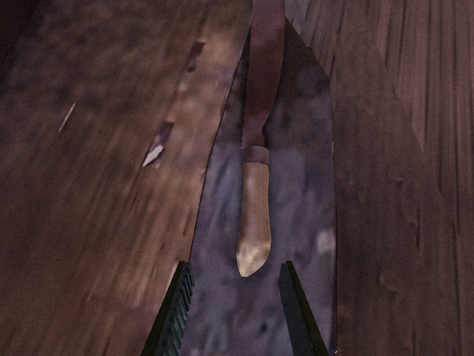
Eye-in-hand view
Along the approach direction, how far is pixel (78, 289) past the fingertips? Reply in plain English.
The approach-axis offset between the TCP and pixel (78, 289) is 0.102 m.
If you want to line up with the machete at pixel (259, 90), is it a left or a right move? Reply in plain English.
To reach the machete, the hand has to go right.
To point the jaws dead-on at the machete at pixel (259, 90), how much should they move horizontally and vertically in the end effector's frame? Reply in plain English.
To center the machete at pixel (259, 90) on the tool axis, the gripper moves 0.035 m right and 0.117 m up.
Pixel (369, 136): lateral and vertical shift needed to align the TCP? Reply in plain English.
For the TCP to aim directly at pixel (369, 136), the required in-plane correction is 0.286 m right and 0.034 m up.
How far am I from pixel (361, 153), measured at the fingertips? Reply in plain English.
From the fingertips, the distance to pixel (361, 153) comes to 0.361 m.
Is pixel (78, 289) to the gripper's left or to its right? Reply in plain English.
The side of the gripper that pixel (78, 289) is on is the left.
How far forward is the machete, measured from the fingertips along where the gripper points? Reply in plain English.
Moving straight along its axis, the tool tip reaches the level of the machete after 0.207 m.
